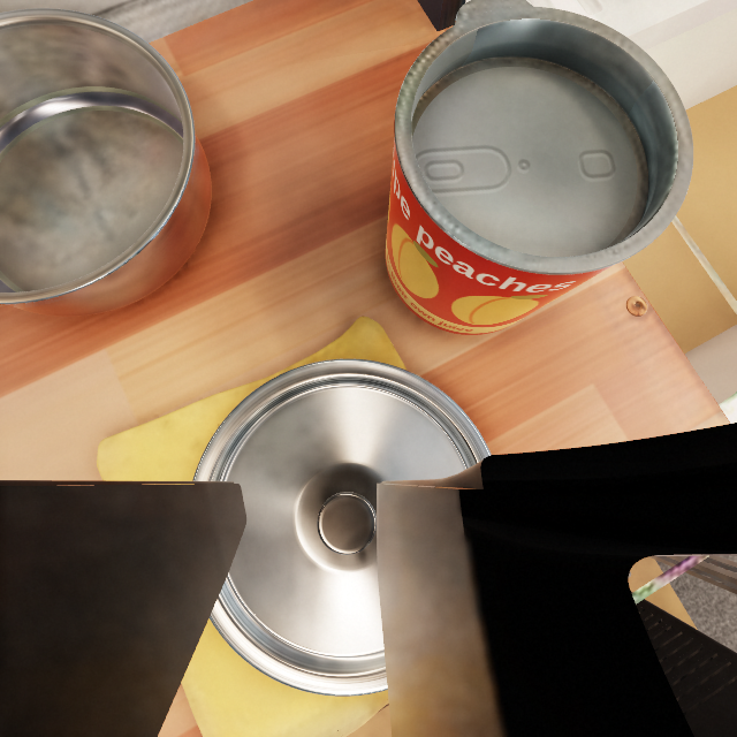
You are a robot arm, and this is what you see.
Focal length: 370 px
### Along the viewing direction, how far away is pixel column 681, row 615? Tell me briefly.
Looks like 449 millimetres.

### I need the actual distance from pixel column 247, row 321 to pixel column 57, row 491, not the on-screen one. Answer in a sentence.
The distance is about 100 millimetres.

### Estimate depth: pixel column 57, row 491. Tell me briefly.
Roughly 35 millimetres from the viewpoint.

